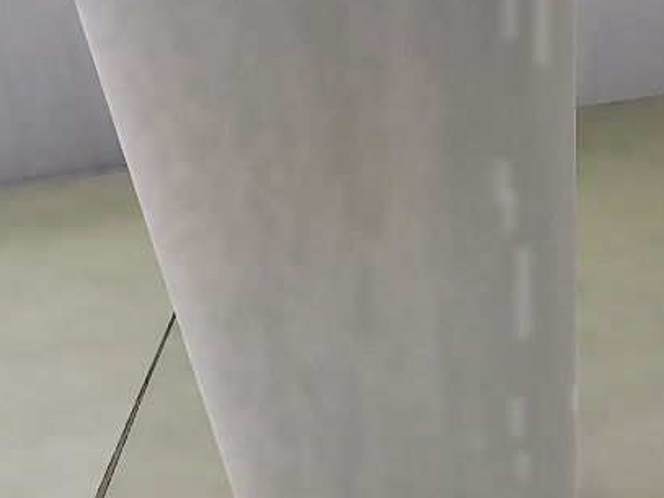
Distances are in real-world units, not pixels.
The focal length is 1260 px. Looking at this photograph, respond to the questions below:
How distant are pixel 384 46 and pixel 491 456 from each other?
0.225 ft

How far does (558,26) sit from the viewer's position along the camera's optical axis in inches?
7.22

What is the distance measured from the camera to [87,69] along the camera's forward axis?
1.626 feet

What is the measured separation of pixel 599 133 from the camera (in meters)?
0.456

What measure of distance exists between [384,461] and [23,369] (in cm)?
17.3

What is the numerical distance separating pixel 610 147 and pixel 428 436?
0.876ft

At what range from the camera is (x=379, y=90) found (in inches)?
6.61

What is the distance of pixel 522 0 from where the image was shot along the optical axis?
174 mm

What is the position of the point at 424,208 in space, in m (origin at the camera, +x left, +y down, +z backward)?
(-0.013, -0.006, -0.176)

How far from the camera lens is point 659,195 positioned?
38.9cm

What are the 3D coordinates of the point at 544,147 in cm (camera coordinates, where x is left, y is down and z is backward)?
(-3.1, -1.5, -18.6)

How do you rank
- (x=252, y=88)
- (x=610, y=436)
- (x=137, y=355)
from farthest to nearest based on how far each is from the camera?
(x=137, y=355), (x=610, y=436), (x=252, y=88)

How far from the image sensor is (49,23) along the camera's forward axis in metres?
0.490

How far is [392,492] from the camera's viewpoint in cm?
19.6

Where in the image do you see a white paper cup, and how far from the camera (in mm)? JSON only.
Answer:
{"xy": [354, 186], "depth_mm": 173}

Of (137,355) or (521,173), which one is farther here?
(137,355)
